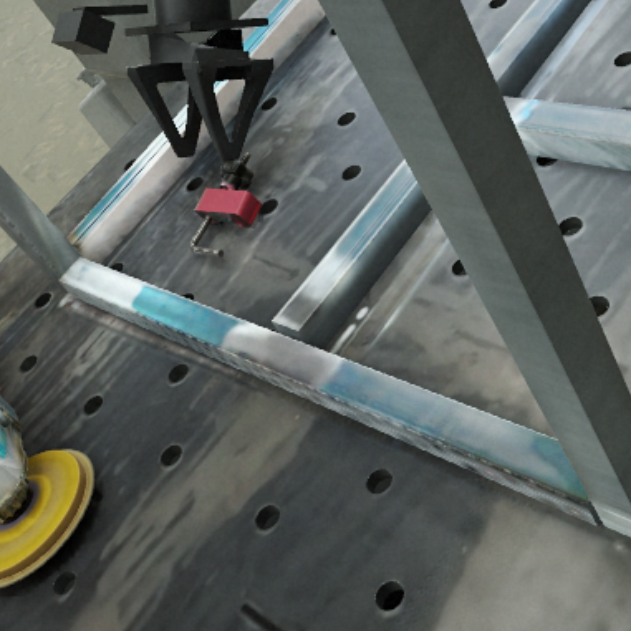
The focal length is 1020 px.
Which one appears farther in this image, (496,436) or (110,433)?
(110,433)

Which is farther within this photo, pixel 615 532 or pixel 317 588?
pixel 317 588

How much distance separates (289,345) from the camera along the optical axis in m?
0.645

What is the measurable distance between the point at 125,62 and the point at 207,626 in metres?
0.772

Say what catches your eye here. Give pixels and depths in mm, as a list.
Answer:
- red small clamp (207,209): 788 mm

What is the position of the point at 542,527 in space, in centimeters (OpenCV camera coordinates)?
(11.3, 10.5, 50.5)

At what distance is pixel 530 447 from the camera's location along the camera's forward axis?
0.511 meters

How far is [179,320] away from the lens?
714mm

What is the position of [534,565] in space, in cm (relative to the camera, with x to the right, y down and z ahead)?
(10.6, 12.1, 49.4)

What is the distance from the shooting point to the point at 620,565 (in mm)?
473

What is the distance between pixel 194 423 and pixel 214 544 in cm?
9.9

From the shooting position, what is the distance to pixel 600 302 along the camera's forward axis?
58.6cm

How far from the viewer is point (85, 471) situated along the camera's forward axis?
2.220 ft

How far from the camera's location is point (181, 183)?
0.873 meters

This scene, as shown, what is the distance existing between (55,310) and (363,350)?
310 mm

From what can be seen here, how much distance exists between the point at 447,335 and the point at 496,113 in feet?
1.020

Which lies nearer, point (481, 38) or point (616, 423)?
point (616, 423)

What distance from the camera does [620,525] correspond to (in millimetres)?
475
